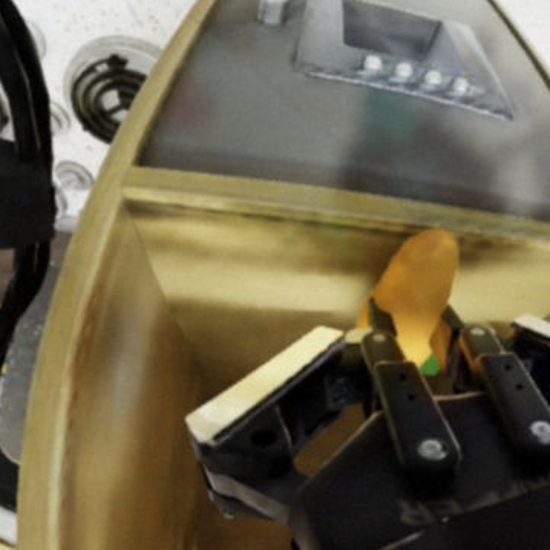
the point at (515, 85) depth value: 20.4 cm.
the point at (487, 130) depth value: 17.5 cm.
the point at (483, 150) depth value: 16.6 cm.
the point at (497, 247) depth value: 14.5 cm.
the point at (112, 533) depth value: 13.0 cm.
